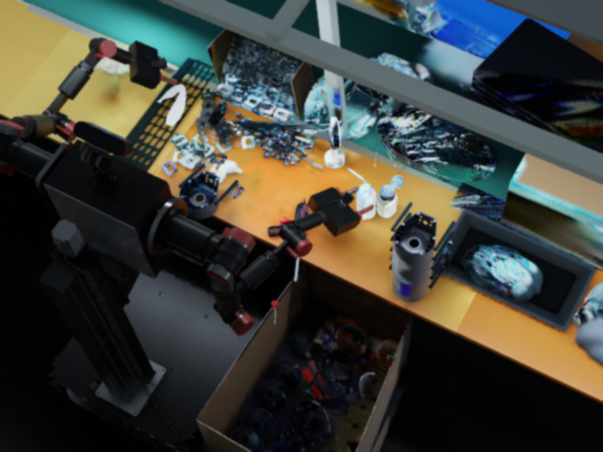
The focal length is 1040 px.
Comparing the surface at (183, 254) and the black slotted tray near (143, 123), the more distant object is the black slotted tray near (143, 123).
Seen from the camera, the surface at (378, 274) lies at a depth of 10 ft.
Relative to the camera, the white strip near (175, 109) sits at a depth of 12 ft.
The range from the camera to the round housing near (210, 194) is 11 ft.
The depth of the surface at (356, 185) is 11 ft.
The surface at (334, 335) sits 12 ft from the camera.
